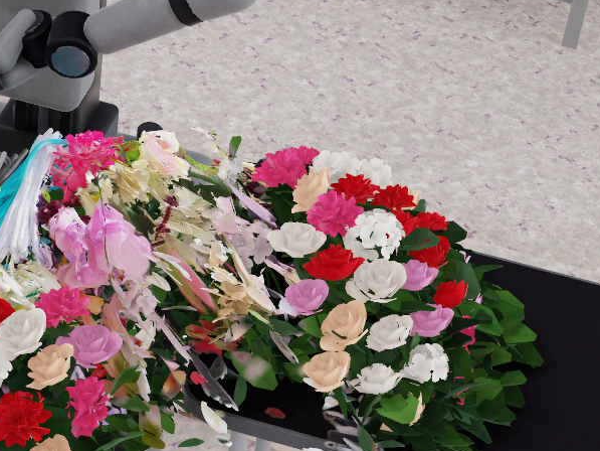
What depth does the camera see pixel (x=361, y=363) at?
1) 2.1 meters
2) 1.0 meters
1

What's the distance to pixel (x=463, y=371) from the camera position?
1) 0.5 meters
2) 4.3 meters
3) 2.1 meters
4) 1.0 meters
3

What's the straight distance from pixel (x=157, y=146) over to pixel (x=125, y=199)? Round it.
0.1 meters

